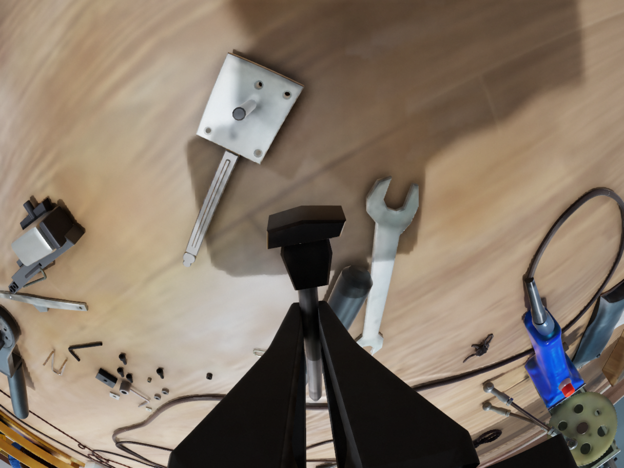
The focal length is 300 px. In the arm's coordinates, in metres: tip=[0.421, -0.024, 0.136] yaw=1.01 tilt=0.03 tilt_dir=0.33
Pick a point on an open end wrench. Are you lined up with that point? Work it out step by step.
Open end wrench: at (383, 263)
Going straight down, the gripper lands at: (303, 251)
Offset right in the picture ≈ 0.041 m
Offset up in the picture ≈ -0.009 m
Picture right, in the arm's axes = (cos(yaw), sin(yaw)) = (cos(1.01), sin(1.01)) = (0.532, 0.847)
Picture up, in the arm's axes = (-sin(yaw), cos(yaw)) = (-0.847, 0.532)
Move = offset right * picture right + offset up * picture up = 0.041 * (0.532, 0.847) + (-0.009) * (-0.847, 0.532) = (0.029, 0.030) m
New position = tip + move = (0.421, -0.024) + (0.029, 0.030) = (0.450, 0.006) m
Length of the move = sqrt(0.029^2 + 0.030^2) = 0.042 m
Lined up (within 0.02 m)? 0.042 >= 0.02, so no
